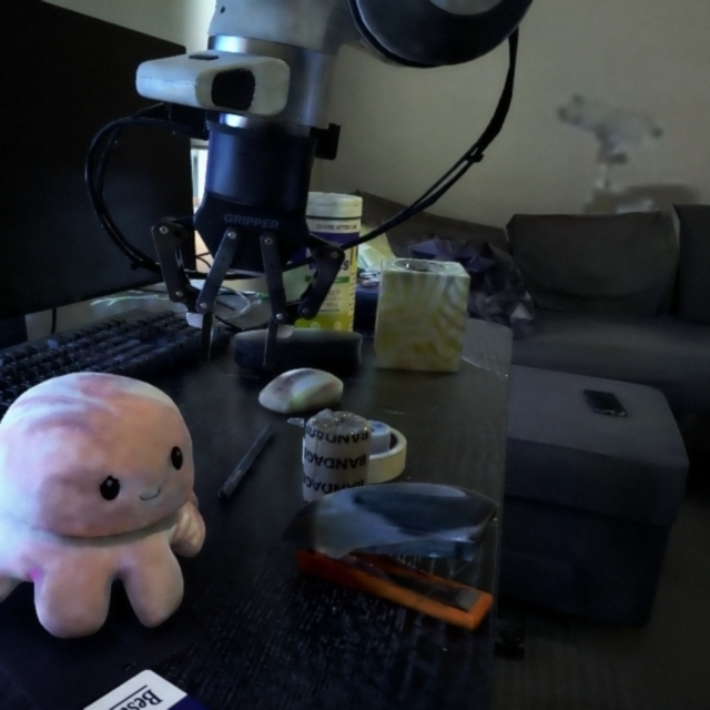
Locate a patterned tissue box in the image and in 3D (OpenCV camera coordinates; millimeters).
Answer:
[411,335], at (73, -25, 955)

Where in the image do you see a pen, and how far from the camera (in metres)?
(222,497), 0.582 metres

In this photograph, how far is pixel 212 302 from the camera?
536 mm

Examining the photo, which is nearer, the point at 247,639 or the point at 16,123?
the point at 247,639

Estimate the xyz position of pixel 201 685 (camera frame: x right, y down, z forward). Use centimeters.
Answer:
(-8.1, 17.4, 38.8)

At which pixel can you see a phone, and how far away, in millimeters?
(604, 398), 1829 millimeters

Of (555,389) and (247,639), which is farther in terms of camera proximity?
(555,389)

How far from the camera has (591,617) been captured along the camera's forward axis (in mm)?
1628

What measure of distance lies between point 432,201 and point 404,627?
349 mm

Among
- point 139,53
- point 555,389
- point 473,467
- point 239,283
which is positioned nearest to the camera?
point 473,467

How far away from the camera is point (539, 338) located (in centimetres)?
230.6

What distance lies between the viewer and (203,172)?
2.312 m

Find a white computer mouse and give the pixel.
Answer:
(279, 392)

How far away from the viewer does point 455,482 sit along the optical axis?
64.8 cm

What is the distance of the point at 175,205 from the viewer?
3.303ft

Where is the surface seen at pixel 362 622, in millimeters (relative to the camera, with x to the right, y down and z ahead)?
(4, 163, 447)

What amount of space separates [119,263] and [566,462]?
1.045 m

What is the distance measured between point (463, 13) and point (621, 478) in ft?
4.327

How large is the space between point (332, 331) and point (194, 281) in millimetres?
326

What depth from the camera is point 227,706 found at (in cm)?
37.5

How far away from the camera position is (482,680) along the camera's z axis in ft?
1.328
